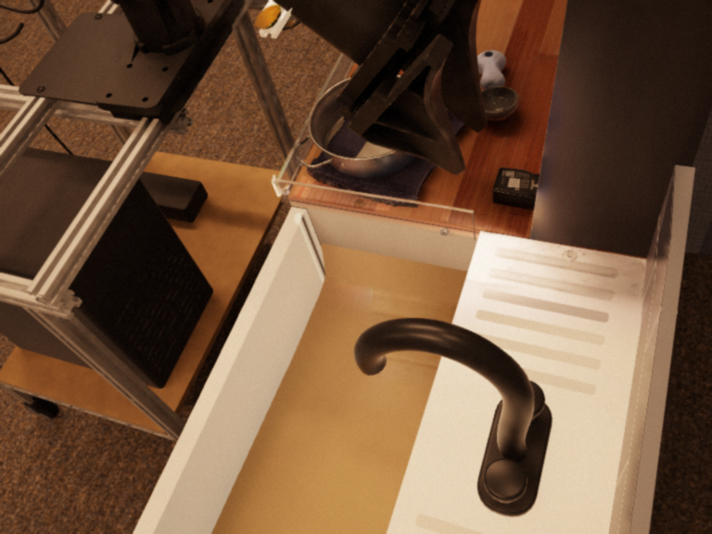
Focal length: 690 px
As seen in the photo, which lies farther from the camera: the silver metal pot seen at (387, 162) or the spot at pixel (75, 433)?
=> The spot at pixel (75, 433).
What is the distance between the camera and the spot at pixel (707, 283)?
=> 1.008 m.
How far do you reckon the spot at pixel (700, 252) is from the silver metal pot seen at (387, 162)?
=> 0.714 m.
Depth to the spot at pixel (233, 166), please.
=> 1.080 m.
